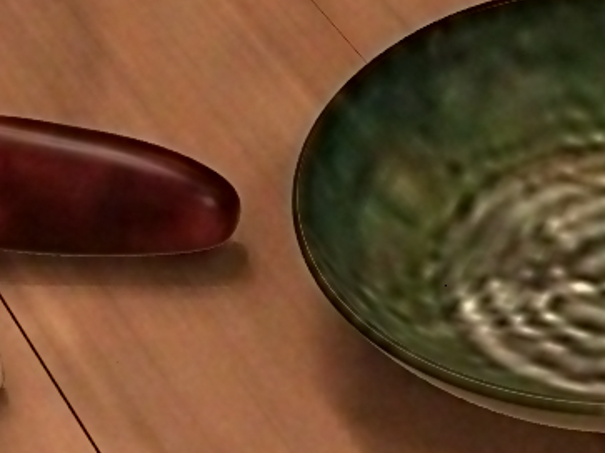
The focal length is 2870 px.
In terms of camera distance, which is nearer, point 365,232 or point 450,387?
point 450,387

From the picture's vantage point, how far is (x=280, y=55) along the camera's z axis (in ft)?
3.356

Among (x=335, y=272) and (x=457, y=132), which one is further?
(x=457, y=132)

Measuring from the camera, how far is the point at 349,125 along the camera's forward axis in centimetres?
92.3

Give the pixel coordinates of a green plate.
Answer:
[555, 172]

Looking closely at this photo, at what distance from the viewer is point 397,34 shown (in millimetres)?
1027

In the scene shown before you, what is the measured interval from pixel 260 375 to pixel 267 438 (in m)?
0.028

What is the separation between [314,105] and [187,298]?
10.6 cm

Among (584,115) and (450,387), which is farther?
(584,115)

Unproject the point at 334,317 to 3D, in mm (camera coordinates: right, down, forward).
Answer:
(10, 29, 914)

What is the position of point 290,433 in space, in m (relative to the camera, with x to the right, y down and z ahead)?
(-0.004, 0.063, 0.875)

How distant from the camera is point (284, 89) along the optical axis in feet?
3.306

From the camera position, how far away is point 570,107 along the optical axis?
3.133ft

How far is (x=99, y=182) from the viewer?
924 mm

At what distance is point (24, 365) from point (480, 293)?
146mm

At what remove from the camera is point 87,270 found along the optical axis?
3.087ft

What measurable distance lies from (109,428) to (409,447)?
0.306ft

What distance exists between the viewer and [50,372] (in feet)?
2.969
